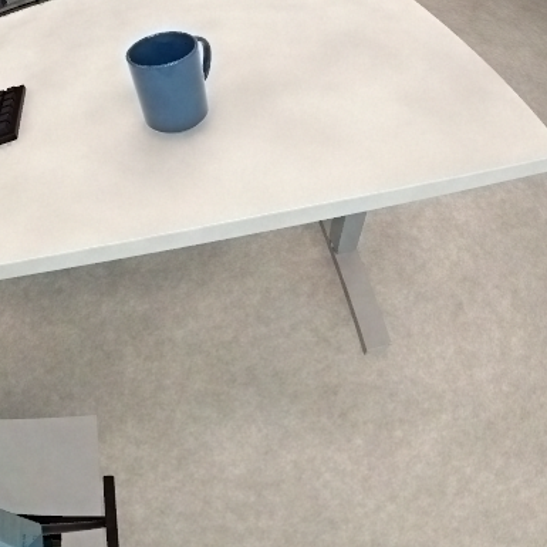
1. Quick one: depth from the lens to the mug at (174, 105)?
413 mm.
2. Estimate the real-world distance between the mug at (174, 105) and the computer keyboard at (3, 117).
260 mm.
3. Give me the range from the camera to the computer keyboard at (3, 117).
452 mm.
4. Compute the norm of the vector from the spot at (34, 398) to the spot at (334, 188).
987 mm.
